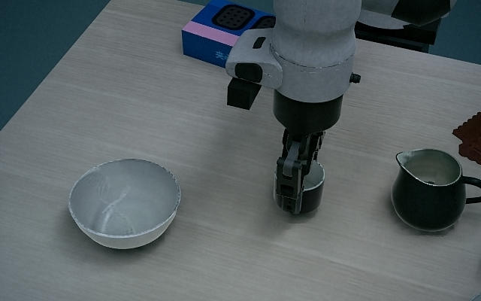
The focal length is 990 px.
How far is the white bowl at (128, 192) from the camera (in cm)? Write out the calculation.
Actual size ≈ 12.4 cm
Edge pixels: (68, 203), (178, 203)
Size in pixels = 178 − 68 = 110 px
Distance = focal length × actual size / size in pixels = 990 × 12.4 / 110 = 111.6 cm
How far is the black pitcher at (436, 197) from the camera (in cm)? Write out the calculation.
Actual size ≈ 9.7 cm
Edge pixels: (436, 148), (436, 231)
Size in pixels = 231 − 148 = 83 px
Distance = focal length × actual size / size in pixels = 990 × 9.7 / 83 = 115.7 cm
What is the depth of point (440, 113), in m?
1.322
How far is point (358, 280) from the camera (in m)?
1.100
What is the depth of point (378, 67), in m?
1.396
